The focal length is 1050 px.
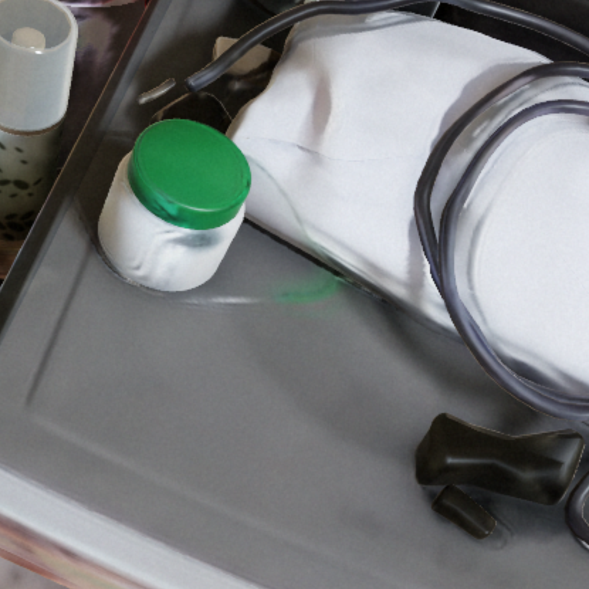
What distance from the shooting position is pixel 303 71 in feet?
1.448

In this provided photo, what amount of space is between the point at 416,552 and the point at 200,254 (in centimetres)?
13.2

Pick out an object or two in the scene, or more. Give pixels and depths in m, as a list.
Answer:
- white jar [136, 244]: 0.379 m

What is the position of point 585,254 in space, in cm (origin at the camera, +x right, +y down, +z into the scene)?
(12.2, -1.7, 44.0)

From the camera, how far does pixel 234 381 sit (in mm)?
389

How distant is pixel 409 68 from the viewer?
465 millimetres

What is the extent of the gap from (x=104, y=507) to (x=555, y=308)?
7.74 inches

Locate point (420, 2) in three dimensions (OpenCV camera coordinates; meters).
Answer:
(0.058, -0.133, 0.479)

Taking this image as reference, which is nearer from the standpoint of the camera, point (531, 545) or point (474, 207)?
point (531, 545)

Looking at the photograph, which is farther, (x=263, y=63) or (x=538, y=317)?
(x=263, y=63)

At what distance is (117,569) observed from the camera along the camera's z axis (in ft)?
1.129

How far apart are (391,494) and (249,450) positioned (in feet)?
0.181

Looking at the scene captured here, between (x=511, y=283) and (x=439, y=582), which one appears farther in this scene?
(x=511, y=283)

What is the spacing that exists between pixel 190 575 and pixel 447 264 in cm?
15.5

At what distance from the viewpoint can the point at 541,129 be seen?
1.509 ft

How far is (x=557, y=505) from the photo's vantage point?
0.405 meters

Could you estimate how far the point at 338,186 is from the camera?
41.8 centimetres

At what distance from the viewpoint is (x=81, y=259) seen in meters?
0.396
